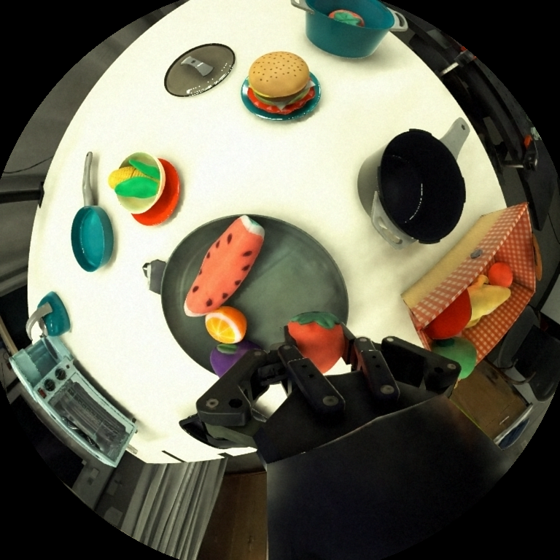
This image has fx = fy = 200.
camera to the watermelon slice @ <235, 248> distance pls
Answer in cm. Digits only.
20
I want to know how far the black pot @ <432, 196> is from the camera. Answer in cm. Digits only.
20
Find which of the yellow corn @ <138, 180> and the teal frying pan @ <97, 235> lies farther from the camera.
teal frying pan
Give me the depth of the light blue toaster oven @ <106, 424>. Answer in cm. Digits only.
34
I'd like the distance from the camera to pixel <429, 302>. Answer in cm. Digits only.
19
